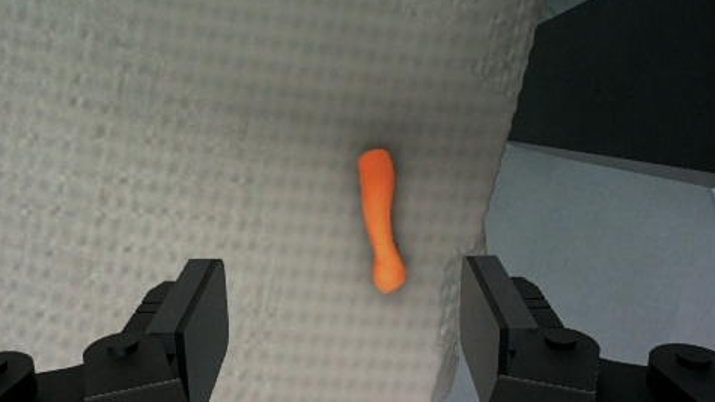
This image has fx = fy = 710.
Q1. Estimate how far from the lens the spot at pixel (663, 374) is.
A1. 10 centimetres

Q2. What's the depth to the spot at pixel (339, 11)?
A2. 35 centimetres

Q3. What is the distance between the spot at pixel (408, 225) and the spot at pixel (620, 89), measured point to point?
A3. 25 centimetres

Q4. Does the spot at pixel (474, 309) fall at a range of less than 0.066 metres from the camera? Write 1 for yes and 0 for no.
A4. 0

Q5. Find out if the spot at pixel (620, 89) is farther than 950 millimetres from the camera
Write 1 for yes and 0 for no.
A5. 0

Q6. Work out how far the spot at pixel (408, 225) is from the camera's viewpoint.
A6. 36 centimetres

